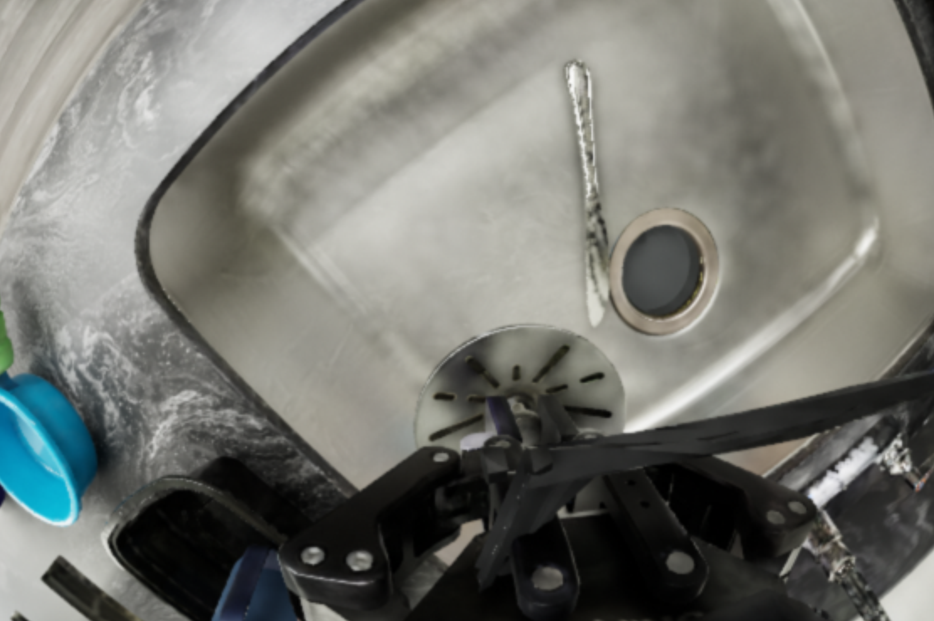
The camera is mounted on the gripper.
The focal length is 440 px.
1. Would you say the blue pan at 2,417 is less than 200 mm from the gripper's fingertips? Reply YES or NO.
NO
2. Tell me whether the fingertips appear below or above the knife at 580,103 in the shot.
below
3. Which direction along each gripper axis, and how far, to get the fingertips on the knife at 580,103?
right by 74 mm; up by 173 mm; forward by 163 mm
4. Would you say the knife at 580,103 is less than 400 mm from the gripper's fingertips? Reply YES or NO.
YES
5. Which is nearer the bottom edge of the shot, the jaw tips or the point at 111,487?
the point at 111,487
